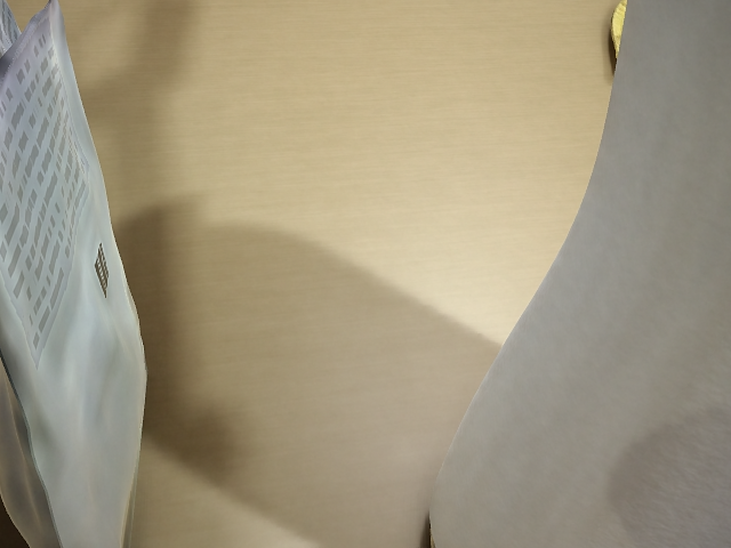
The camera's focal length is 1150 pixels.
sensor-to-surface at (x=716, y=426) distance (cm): 35
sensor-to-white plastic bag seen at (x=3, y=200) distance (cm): 32
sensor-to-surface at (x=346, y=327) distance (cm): 58
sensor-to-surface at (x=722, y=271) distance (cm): 32
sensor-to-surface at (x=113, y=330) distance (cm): 43
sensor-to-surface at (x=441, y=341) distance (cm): 58
